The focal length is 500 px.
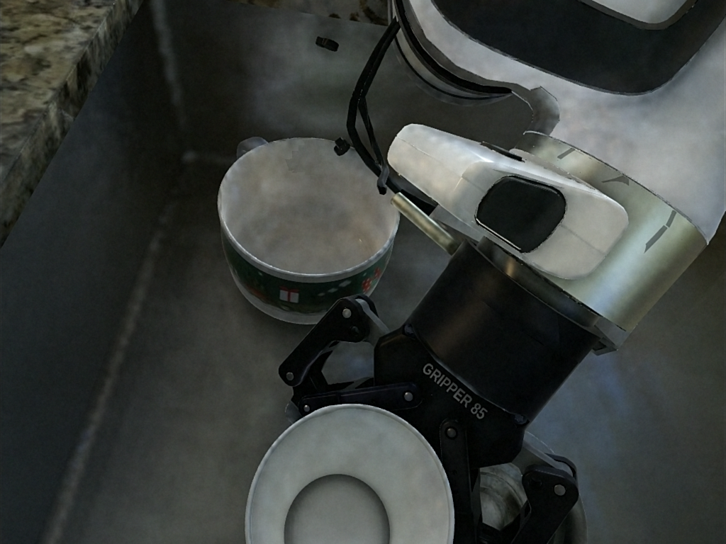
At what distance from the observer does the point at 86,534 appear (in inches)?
11.05

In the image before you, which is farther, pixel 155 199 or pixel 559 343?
pixel 155 199

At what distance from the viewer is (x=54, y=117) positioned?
0.759 ft

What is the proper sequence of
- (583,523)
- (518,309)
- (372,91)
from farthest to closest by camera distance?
(372,91)
(583,523)
(518,309)

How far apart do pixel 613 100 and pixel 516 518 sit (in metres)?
0.20

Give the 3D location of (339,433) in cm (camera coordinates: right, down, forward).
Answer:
(-1.2, 8.2, 25.2)

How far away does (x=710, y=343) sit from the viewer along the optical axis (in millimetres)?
414

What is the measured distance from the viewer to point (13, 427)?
23.5 cm

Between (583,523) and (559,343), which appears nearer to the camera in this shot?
(559,343)

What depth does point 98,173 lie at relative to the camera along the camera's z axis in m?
0.29

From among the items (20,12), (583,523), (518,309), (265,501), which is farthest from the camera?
(583,523)

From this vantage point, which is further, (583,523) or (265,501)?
(583,523)

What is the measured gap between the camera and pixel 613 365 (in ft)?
1.28

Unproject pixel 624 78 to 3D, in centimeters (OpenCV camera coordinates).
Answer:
(8.6, -6.4, 16.4)

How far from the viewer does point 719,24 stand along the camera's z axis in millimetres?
161

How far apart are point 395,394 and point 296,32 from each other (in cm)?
26.0

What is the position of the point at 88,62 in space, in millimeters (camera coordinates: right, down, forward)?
(-142, -108, 256)

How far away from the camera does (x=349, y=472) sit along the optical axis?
30.2 cm

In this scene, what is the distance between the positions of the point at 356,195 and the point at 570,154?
216 millimetres

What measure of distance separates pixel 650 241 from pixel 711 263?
0.36 m

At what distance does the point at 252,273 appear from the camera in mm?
303

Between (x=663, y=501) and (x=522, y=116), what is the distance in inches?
11.69

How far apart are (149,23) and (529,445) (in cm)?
35.3
